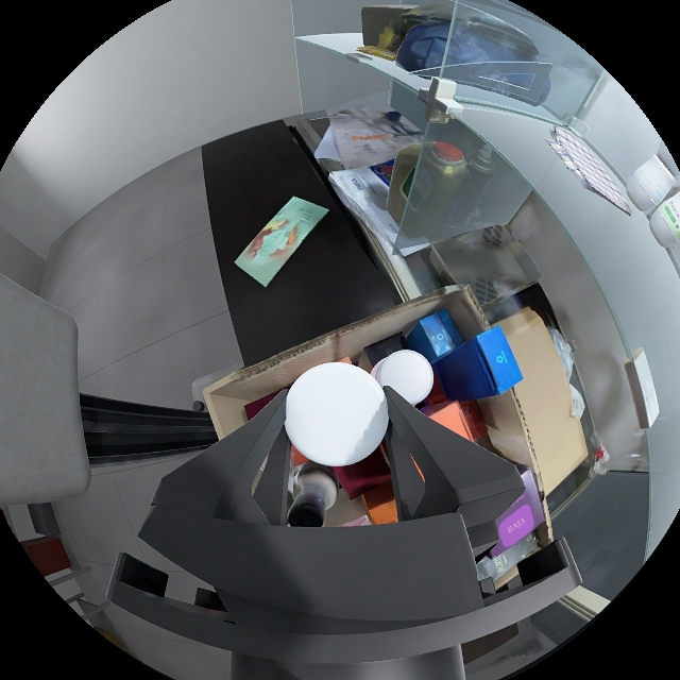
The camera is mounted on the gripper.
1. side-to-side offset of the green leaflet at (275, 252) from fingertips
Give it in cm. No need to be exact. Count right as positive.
-10
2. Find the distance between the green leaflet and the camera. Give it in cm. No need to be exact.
45
